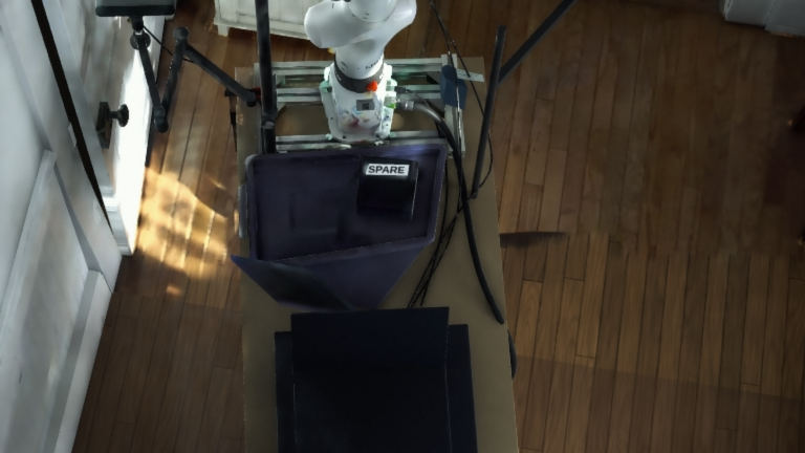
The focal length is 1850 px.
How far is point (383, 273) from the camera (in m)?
4.24
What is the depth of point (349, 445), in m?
4.03
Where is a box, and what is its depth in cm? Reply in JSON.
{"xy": [376, 197], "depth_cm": 414.2}
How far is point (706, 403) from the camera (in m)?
5.04
